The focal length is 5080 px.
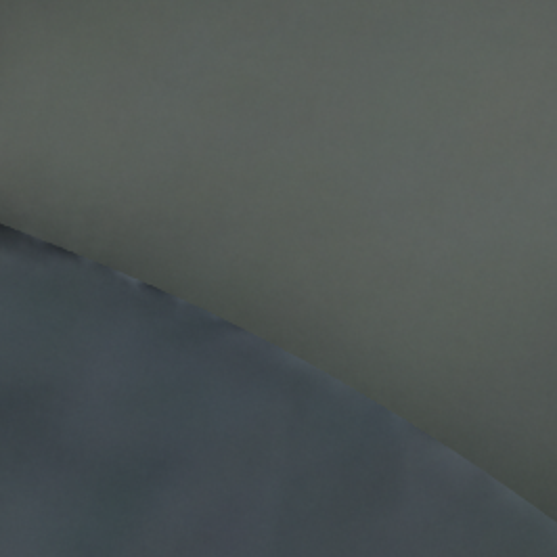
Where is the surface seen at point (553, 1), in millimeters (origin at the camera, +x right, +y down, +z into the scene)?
(35, -36, 654)

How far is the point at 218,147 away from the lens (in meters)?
0.64

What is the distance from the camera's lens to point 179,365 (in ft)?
1.91

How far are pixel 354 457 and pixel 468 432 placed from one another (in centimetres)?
5.3

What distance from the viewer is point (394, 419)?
58.0 centimetres

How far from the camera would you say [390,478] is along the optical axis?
576mm

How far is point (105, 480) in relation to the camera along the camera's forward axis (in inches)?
22.43

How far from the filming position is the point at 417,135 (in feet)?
2.11

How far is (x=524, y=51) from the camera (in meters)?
0.65

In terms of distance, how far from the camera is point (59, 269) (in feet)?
1.93

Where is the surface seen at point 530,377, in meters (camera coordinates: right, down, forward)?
(0.031, 0.012, 0.631)

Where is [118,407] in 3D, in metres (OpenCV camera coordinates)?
(-0.018, 0.015, 0.576)

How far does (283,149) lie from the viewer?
64.0 cm

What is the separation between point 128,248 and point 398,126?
39 millimetres
